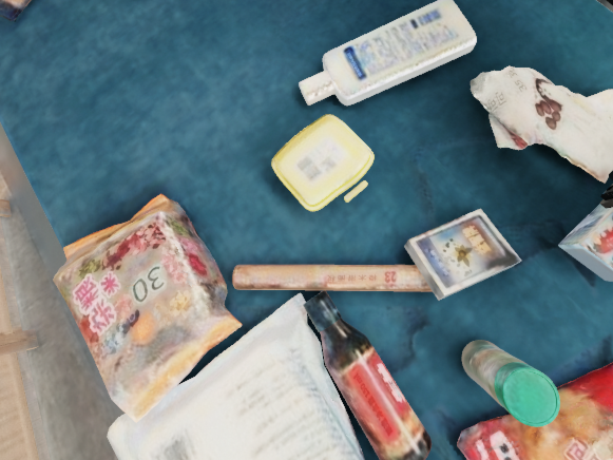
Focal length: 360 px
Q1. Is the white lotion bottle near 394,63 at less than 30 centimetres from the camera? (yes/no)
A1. No.

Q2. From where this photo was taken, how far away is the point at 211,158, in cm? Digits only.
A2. 43.9

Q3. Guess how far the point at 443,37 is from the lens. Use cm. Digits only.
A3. 38.4

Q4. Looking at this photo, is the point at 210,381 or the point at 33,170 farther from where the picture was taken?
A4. point at 33,170

